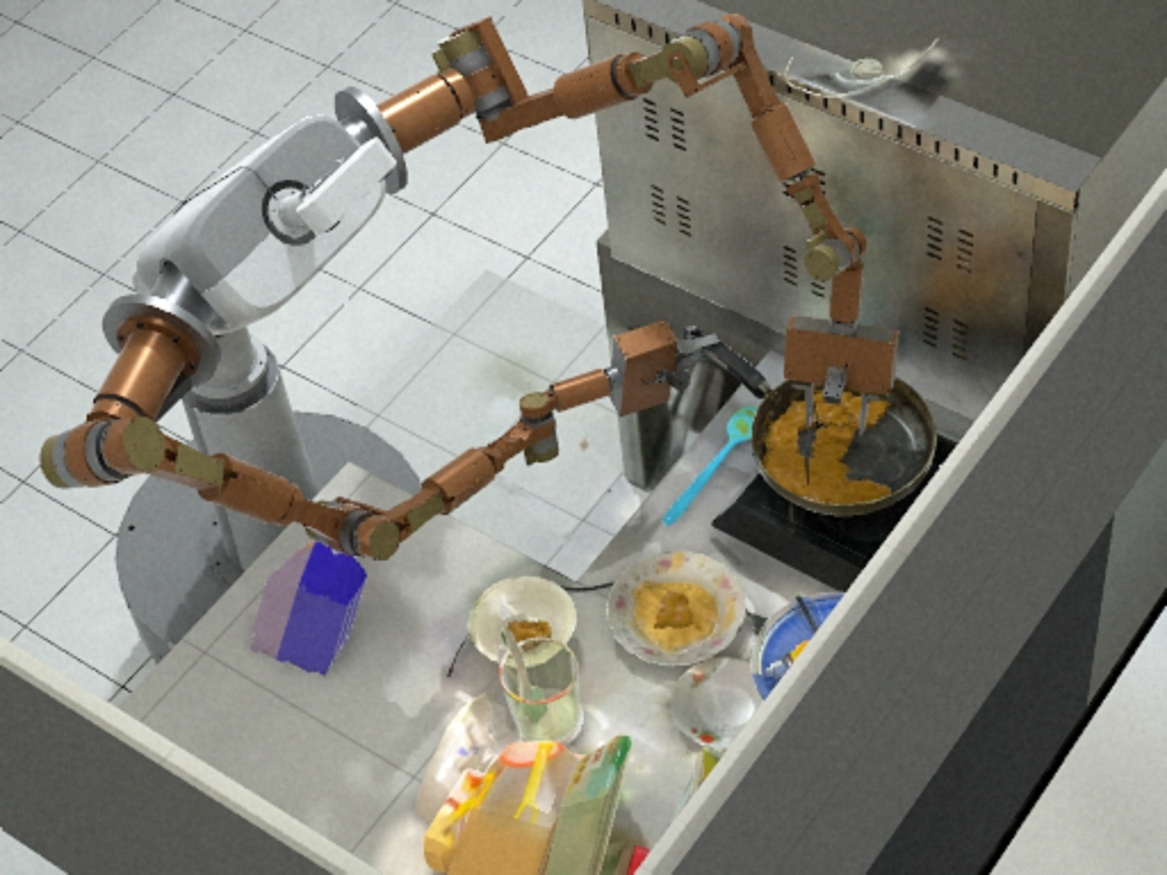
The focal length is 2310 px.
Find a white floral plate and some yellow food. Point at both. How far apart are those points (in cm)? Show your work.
White floral plate: pixel (616, 614), depth ≈ 339.1 cm
Yellow food: pixel (650, 600), depth ≈ 341.4 cm
Difference in the image plane ≈ 5.4 cm
Depth difference = 341.4 − 339.1 = 2.3 cm
Straight-line distance = √(difference in the image plane² + depth difference²) = √(5.4² + 2.3²) = 5.9 cm
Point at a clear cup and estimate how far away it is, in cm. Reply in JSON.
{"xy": [550, 661], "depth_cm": 329.2}
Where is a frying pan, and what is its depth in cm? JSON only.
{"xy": [910, 424], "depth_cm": 341.4}
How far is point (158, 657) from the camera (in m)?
3.934
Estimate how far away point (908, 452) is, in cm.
338.6
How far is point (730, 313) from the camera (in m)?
3.717
